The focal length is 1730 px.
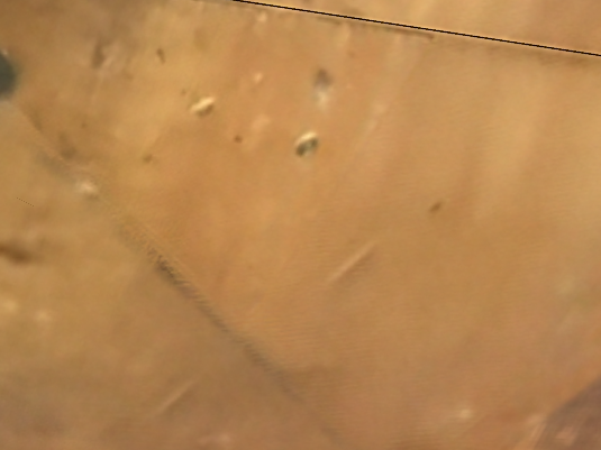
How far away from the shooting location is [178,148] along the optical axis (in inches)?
7.23

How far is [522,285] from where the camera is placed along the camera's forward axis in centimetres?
20.8

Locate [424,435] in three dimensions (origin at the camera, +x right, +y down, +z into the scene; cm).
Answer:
(1.6, 2.7, 22.4)

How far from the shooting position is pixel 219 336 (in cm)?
20.4

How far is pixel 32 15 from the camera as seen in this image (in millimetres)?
169

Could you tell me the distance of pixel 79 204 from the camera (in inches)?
7.34

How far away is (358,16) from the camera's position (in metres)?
0.18

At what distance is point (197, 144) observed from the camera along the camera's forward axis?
184mm

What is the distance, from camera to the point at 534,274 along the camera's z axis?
0.678 feet

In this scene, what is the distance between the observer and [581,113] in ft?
0.62

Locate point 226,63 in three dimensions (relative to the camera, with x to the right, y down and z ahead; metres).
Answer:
(-0.008, -0.017, 0.177)
